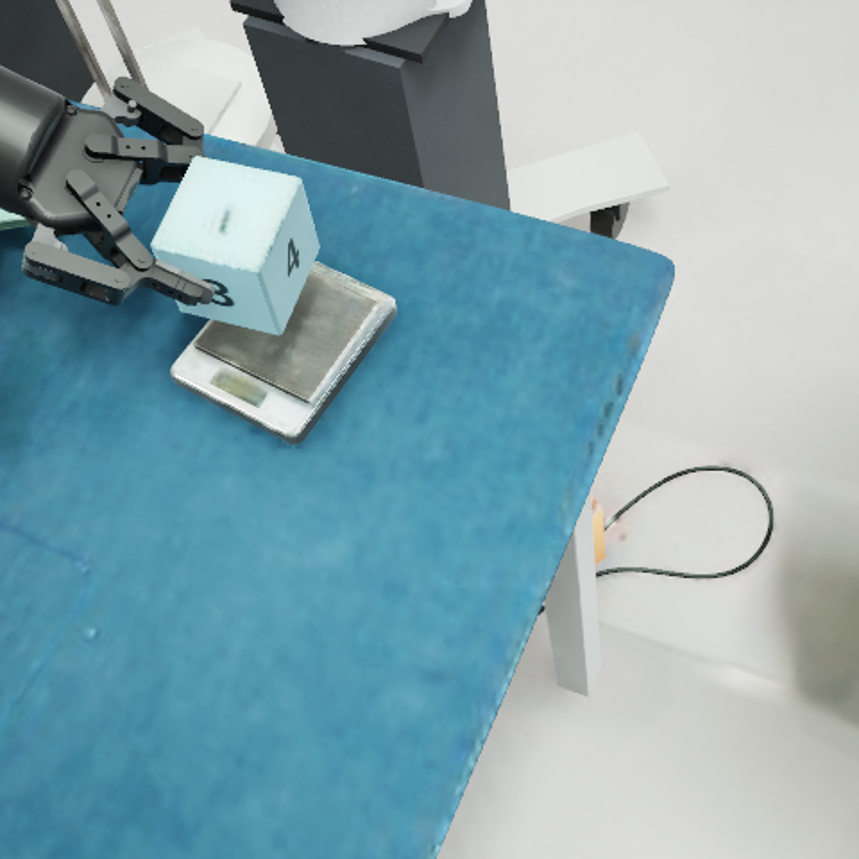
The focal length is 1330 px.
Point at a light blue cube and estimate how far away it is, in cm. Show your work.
Pixel: (206, 240)
Endpoints: (216, 320), (254, 168)
Size in pixels = √((254 - 216)² + (320 - 168)²) = 157 px
Actual size ≈ 9.6 cm
Distance = focal length × actual size / size in pixels = 1330 × 9.6 / 157 = 81.3 cm
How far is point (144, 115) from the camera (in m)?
0.81
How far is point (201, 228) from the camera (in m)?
0.77
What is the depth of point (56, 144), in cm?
77.1
